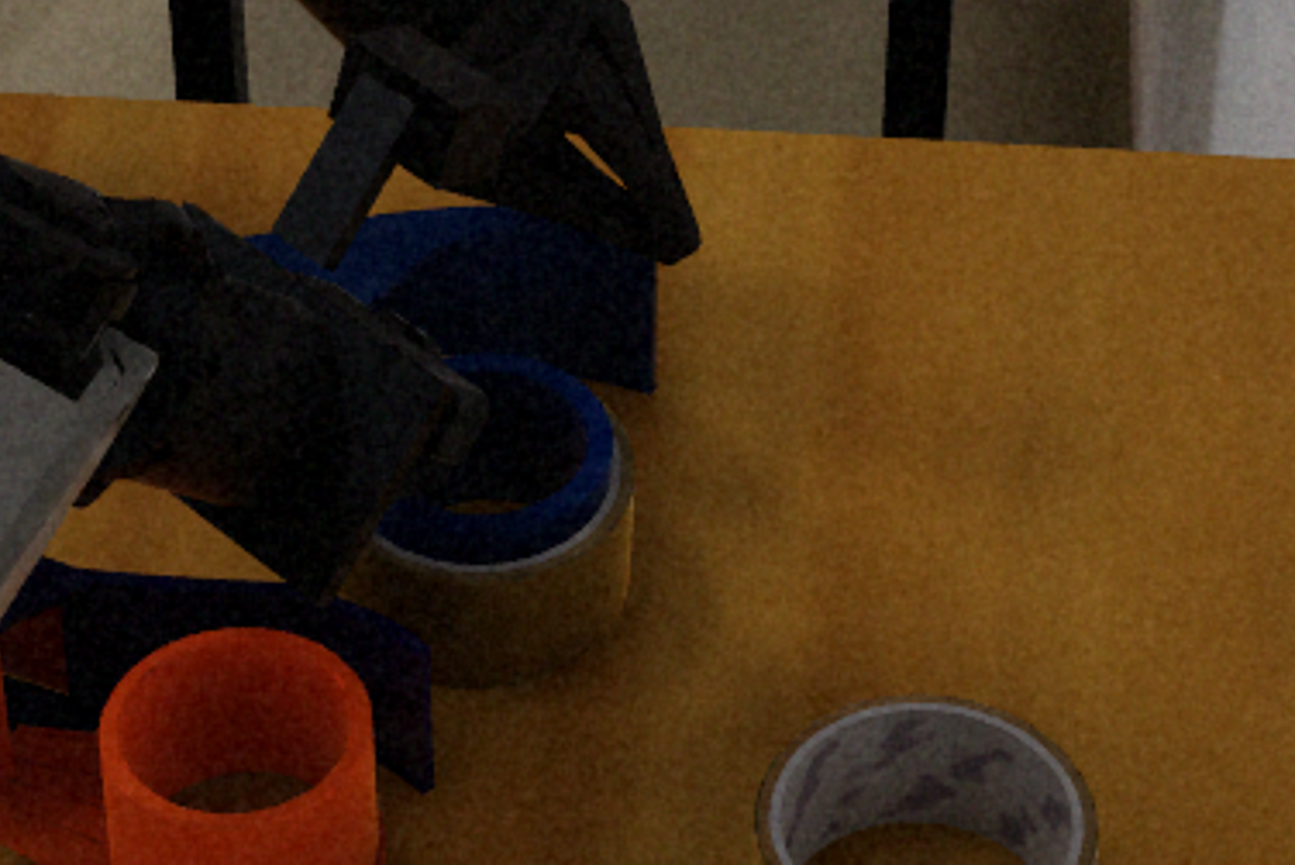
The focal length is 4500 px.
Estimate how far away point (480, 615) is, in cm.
124.9
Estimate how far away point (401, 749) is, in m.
1.240
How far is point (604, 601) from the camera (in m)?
1.276
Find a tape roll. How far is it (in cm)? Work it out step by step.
Location: (1017, 766)
Edge pixels: (765, 778), (1084, 778)
Apparent size = 1084 - 765 = 319 px
True size: about 8.4 cm
Depth = focal length * true size / apparent size = 4500 * 8.4 / 319 = 118.5 cm
